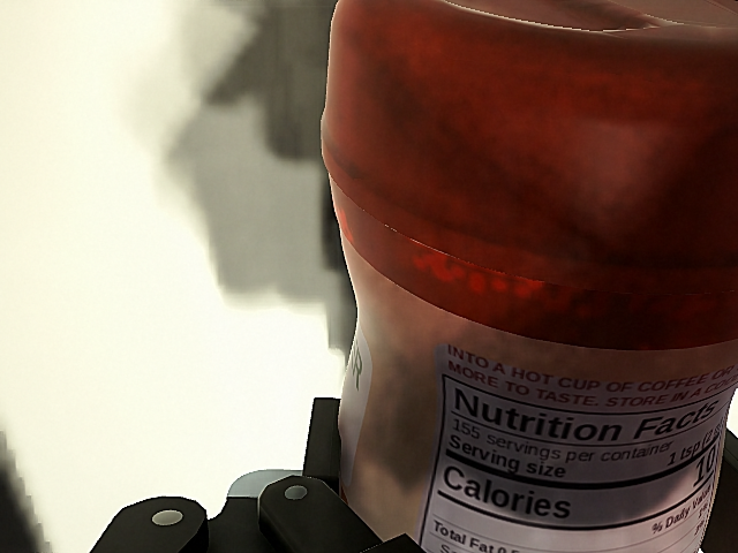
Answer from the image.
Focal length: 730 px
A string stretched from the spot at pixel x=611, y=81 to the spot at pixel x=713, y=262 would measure 23 millimeters.
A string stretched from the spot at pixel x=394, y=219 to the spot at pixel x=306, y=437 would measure 136 millimeters.
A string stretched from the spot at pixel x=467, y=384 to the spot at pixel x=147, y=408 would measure 131 millimeters.
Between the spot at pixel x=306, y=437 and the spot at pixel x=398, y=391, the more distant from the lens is the spot at pixel x=306, y=437.
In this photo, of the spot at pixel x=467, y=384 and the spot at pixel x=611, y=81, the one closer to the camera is the spot at pixel x=611, y=81.
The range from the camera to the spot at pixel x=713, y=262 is 77 millimeters.
